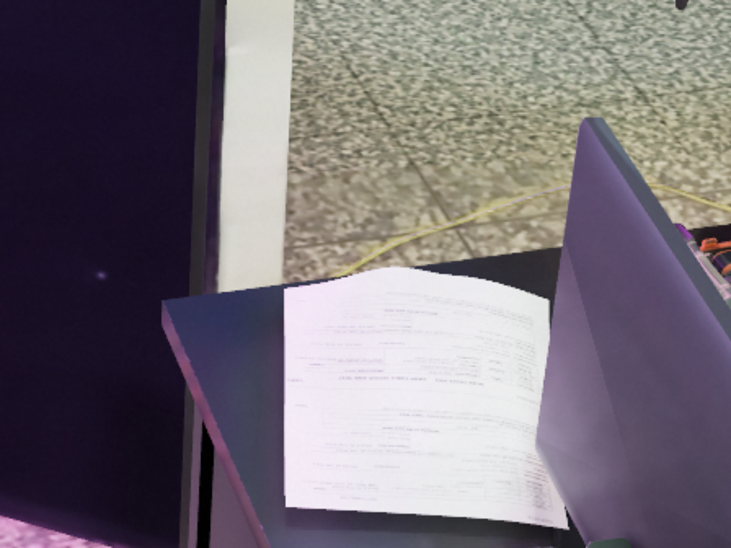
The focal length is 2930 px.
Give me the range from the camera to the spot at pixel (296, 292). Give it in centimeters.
242
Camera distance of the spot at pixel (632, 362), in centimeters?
194
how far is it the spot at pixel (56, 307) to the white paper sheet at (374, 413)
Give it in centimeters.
100
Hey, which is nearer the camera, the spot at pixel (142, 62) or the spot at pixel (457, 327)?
spot at pixel (457, 327)
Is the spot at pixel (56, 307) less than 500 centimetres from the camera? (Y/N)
Y
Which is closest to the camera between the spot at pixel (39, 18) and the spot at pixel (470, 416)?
spot at pixel (470, 416)
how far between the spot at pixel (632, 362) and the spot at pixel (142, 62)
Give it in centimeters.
117
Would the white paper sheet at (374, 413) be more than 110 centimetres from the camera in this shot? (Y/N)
Y
